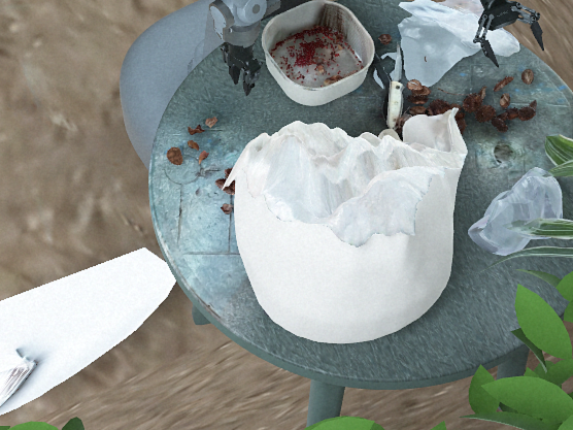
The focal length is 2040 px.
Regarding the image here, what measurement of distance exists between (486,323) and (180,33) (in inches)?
52.99

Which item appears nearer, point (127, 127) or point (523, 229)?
point (523, 229)

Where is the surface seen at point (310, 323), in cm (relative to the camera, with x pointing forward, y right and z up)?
(381.6, 4.5, -20.2)

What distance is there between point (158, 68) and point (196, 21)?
171 millimetres

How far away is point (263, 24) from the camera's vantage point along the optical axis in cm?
435.4

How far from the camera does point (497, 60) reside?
432.9 centimetres

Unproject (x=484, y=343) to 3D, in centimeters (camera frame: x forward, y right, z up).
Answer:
(395.3, 38.4, -24.9)

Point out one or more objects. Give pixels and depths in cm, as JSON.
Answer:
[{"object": "white sack", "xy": [346, 218], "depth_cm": 369.7}, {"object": "plastic container", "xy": [354, 57], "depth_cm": 431.4}, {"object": "crumpled plastic bag", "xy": [545, 201], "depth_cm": 396.8}, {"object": "white handled knife", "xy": [392, 116], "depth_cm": 421.6}]

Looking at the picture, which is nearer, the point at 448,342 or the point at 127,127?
the point at 448,342

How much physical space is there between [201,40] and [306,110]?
0.783 metres

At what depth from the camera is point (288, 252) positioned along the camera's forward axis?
12.237 feet

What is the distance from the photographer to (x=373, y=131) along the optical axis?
421.5cm

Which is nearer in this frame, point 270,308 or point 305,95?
point 270,308

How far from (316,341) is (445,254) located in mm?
303

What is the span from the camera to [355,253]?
12.079ft

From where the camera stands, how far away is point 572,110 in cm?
426.6

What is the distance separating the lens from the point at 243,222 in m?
3.818

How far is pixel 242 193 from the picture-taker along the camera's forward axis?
3822mm
